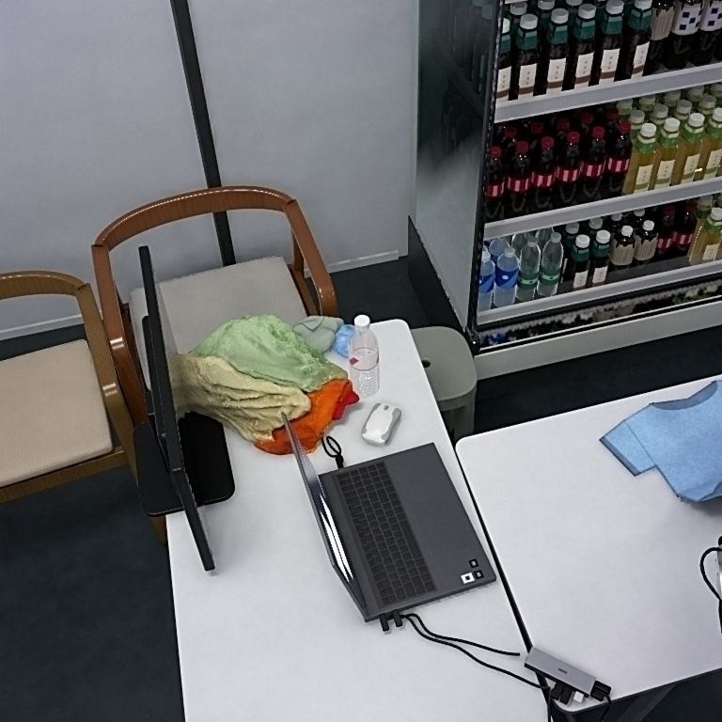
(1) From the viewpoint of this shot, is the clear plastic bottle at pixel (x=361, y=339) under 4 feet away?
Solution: No
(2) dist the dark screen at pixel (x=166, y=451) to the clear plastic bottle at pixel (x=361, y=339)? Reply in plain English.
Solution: Best guess: 1.6 feet.
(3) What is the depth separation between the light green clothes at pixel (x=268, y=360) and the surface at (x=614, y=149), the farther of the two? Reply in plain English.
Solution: My estimate is 1.7 feet.
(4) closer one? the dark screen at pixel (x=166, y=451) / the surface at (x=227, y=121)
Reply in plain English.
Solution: The dark screen at pixel (x=166, y=451) sits closer.
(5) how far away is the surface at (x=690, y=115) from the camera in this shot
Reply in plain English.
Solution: That's 7.9 feet.
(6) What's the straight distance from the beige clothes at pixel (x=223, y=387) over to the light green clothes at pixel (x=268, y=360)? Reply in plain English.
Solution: approx 0.4 feet
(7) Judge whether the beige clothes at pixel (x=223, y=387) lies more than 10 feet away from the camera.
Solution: No
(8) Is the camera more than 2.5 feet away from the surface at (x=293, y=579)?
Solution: Yes
